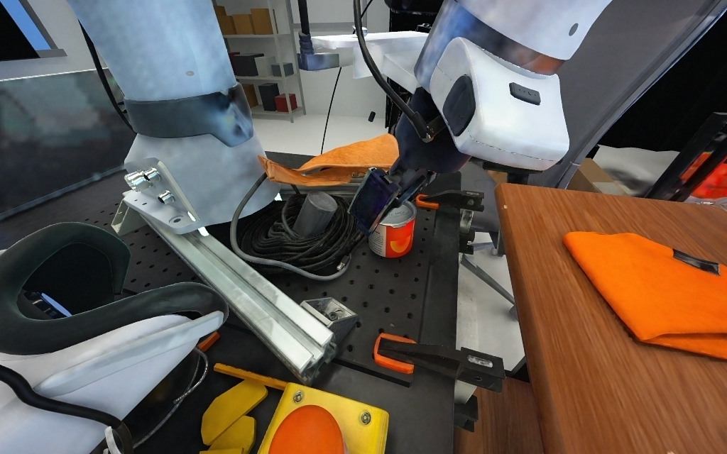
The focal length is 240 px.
Operator: How far is the black cable coil at (299,266) located from the black orange clamp at (473,204) in m? Tell me briefly.
Robot: Around 0.281 metres, point to point.
Operator: How far is the orange folded cloth at (684,294) located from point (462,106) in m? Tell me briefly.
Robot: Around 0.341 metres, point to point.
Operator: How far is point (571,213) located from point (651,231) in m? Tell me briefly.
Robot: Around 0.099 metres, point to point.
Operator: How far is point (96,377) located from point (102,98) in m? Tell me briefly.
Robot: Around 0.703 metres, point to point.
